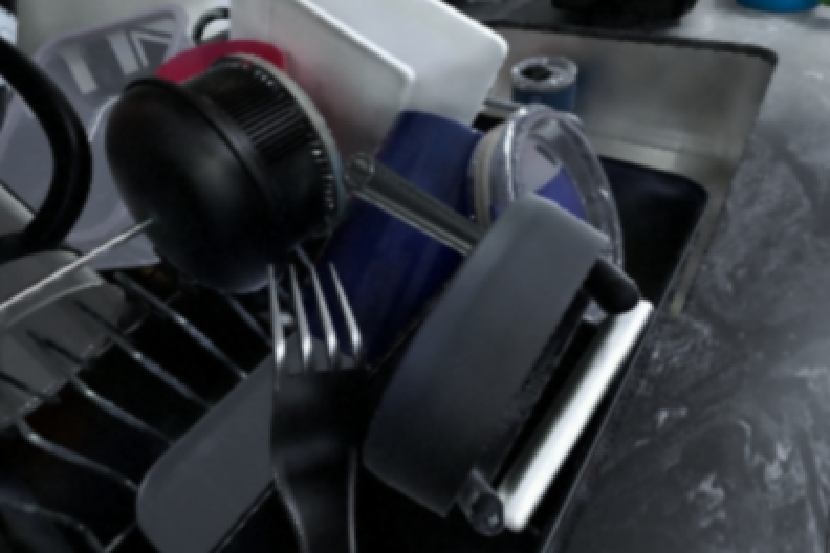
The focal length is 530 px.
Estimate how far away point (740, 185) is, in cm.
44.7
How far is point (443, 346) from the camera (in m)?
0.105
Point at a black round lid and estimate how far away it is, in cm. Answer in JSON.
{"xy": [206, 160], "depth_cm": 18.8}
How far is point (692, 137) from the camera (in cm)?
73.7
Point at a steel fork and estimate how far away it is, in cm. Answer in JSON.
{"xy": [317, 405], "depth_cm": 13.5}
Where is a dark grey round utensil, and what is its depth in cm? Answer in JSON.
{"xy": [501, 288], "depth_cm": 10.7}
